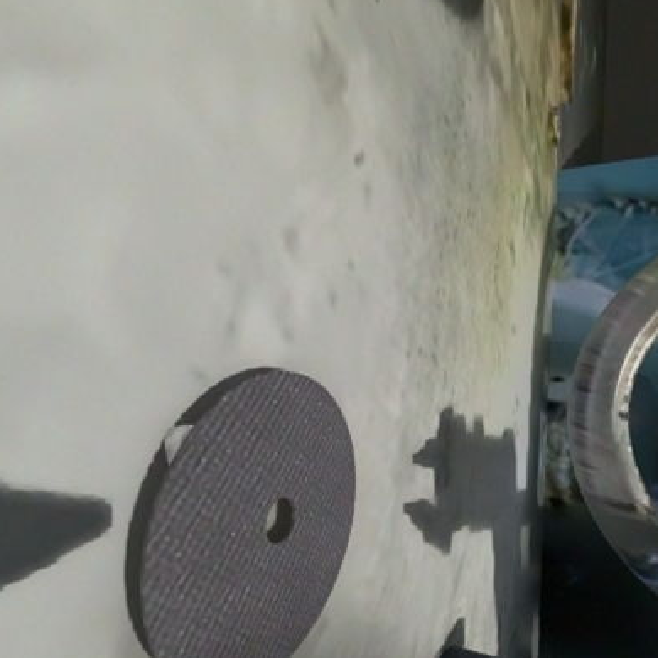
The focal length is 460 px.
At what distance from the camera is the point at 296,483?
169 mm

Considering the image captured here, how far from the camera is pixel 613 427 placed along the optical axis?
561mm

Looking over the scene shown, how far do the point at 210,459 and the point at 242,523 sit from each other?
2.6 centimetres

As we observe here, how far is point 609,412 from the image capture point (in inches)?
22.23

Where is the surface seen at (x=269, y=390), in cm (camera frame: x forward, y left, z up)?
(15.9, 1.8, -2.4)

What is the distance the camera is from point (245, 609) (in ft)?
0.475

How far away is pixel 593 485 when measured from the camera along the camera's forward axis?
551 mm

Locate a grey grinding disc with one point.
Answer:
[210, 645]

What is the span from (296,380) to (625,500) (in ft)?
1.878

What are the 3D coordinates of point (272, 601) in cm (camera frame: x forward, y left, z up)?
(15.5, 1.8, -9.6)

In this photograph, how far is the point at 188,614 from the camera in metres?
0.127

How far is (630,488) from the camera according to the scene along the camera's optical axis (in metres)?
0.533

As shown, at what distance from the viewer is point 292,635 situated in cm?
16.3
